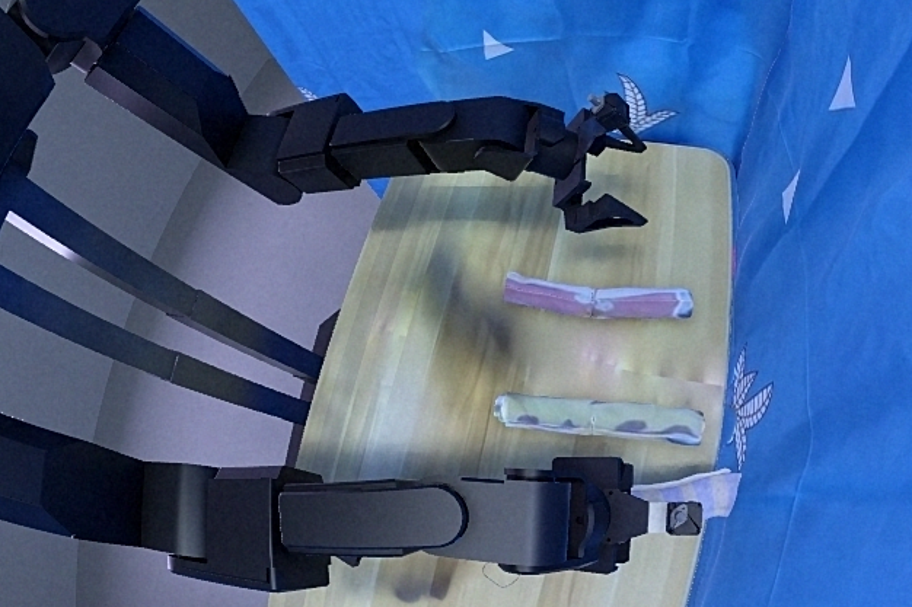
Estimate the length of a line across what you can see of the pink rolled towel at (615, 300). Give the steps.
Physical size ≈ 25.4 cm
Edges: (504, 290), (692, 308)
Size in pixels = √((692 − 504)² + (308 − 290)²) = 189 px
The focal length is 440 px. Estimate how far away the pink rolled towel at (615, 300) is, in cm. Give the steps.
Distance = focal length × physical size / size in pixels = 440 × 25.4 / 189 = 59.1 cm
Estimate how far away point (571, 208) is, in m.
0.469
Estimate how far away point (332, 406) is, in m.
0.638
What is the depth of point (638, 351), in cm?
57.1
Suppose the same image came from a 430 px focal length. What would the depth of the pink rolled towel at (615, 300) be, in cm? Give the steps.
Distance = focal length × physical size / size in pixels = 430 × 25.4 / 189 = 57.8 cm
